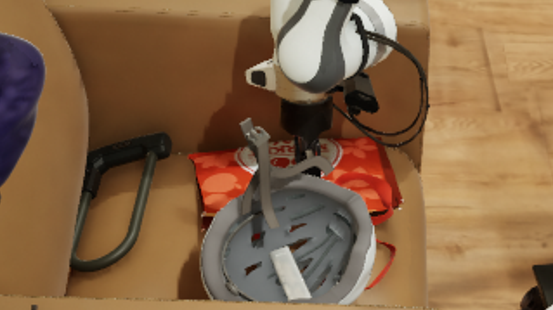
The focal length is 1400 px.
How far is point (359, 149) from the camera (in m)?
2.152
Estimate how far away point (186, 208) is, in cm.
206.7
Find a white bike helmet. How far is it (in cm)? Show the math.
Location: (347, 246)
Endpoints: (223, 206), (374, 253)
Size in pixels = √((374 − 223)² + (253 − 206)²) = 158 px
True size ≈ 21.4 cm
Depth = focal length × true size / size in pixels = 1400 × 21.4 / 158 = 189.6 cm
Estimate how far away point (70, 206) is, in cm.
194.7
